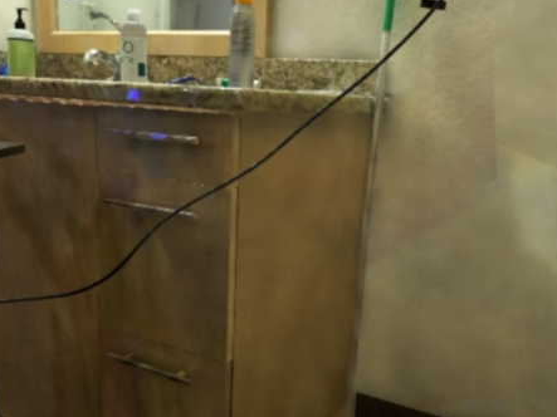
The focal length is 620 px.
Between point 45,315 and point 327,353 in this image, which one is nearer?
point 45,315

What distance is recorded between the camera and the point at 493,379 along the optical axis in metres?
1.351

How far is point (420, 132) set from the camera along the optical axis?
1367 millimetres

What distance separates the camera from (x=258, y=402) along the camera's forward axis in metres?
1.152

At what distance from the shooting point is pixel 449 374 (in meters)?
1.405

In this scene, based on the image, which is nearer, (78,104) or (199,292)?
(199,292)

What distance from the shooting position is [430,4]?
25.16 inches

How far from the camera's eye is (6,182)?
128.7cm

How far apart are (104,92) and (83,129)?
0.379ft

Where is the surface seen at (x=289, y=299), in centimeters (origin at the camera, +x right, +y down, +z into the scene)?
(2.3, 17.9, 120.2)

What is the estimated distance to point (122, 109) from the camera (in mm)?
1092

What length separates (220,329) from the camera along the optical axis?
41.01 inches

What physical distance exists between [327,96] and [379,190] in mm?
363

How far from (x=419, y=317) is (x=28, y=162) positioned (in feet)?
2.984

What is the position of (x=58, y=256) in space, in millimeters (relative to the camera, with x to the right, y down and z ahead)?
(-430, 95, 1234)

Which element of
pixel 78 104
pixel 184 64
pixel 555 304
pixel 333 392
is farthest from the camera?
pixel 184 64

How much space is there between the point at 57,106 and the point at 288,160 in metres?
0.445

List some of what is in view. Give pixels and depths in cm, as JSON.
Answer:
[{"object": "drawer", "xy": [170, 147], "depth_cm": 104.6}, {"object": "soap bottle", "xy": [18, 55], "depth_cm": 170.0}]
